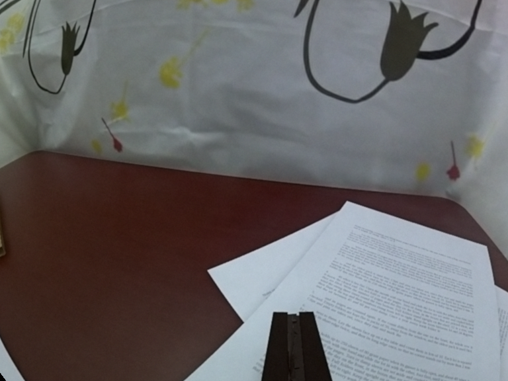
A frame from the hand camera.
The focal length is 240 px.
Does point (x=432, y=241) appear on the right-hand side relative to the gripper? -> Yes.
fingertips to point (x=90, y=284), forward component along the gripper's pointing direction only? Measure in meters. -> 0.061 m from the fingertips.
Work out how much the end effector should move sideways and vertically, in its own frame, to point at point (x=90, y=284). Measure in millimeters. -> The gripper should go 181 mm left and 25 mm down.
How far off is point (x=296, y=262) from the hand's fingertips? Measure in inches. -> About 5.1 in from point (x=296, y=262).
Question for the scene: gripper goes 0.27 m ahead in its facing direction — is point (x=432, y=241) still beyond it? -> No.
